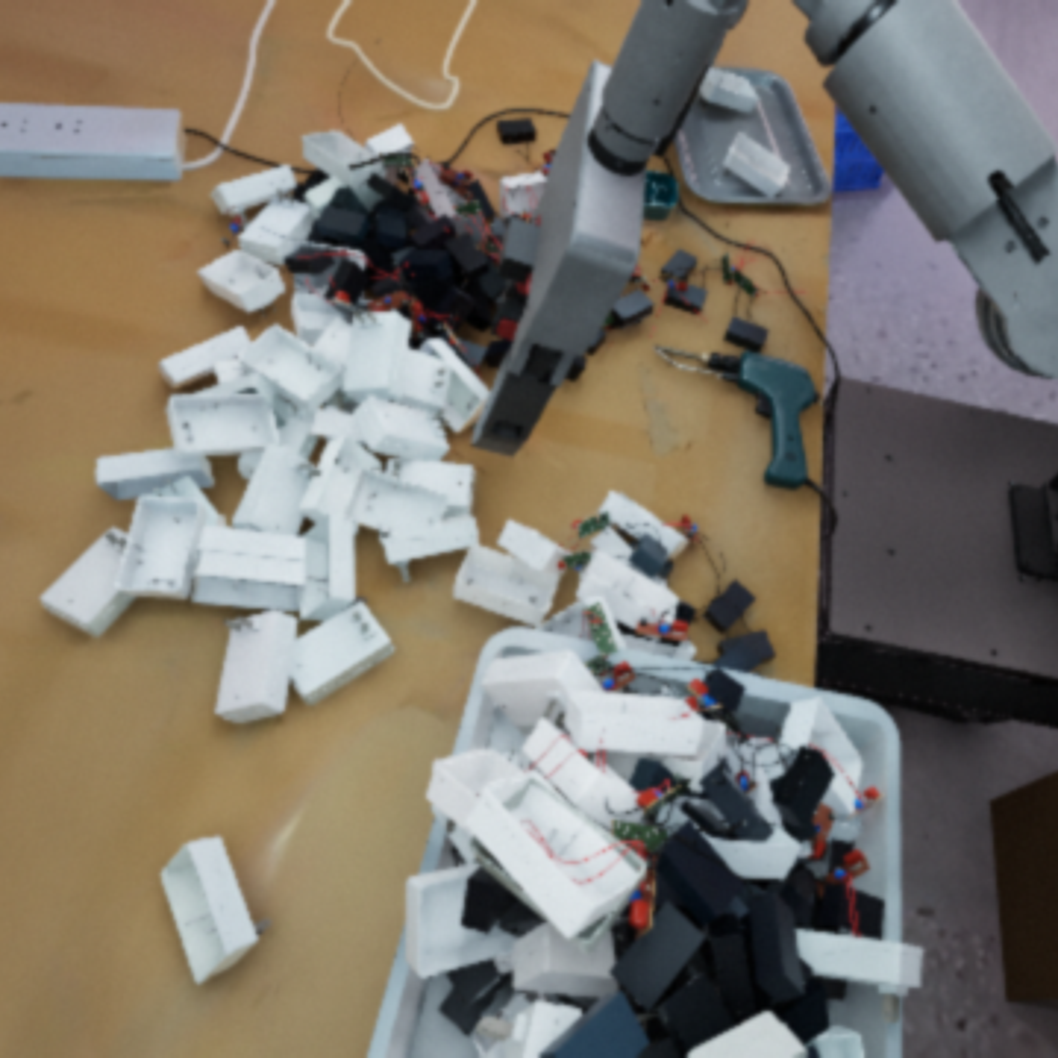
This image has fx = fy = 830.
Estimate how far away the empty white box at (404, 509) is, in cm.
77.8
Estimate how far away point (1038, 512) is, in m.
1.397
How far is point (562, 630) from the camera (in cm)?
73.8
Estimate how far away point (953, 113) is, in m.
0.412
